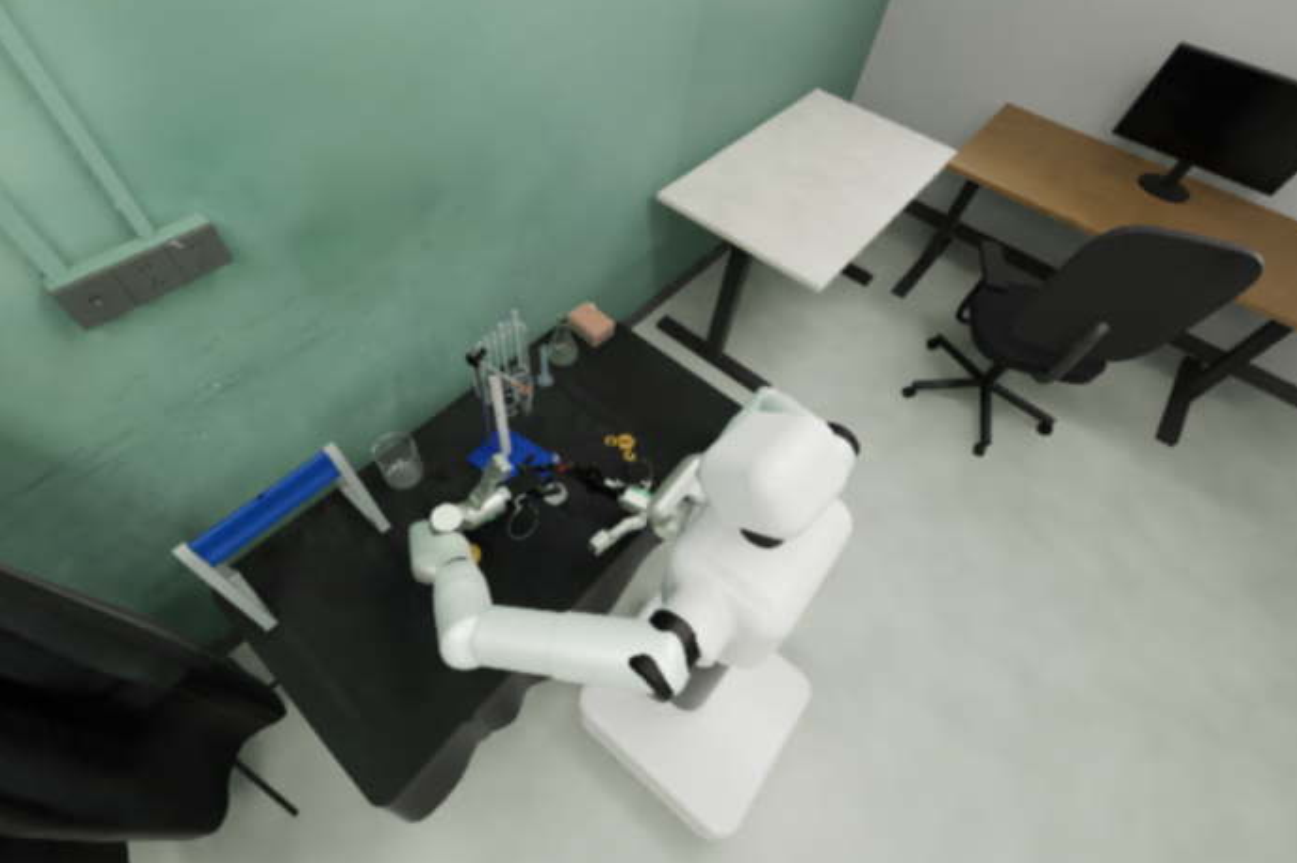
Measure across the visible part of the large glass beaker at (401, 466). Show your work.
Real size ≈ 13.0 cm
Edges: (386, 435), (411, 485)
Size in the image = √((411 − 386)² + (485 − 435)²) = 56 px
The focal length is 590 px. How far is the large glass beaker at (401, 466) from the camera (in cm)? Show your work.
Distance = focal length × real size ÷ size in the image = 590 × 13.0 ÷ 56 = 137.0 cm
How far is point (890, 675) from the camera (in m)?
1.950
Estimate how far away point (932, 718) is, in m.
1.883
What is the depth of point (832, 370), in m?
2.722
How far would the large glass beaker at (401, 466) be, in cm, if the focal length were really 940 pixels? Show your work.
Distance = focal length × real size ÷ size in the image = 940 × 13.0 ÷ 56 = 218.2 cm
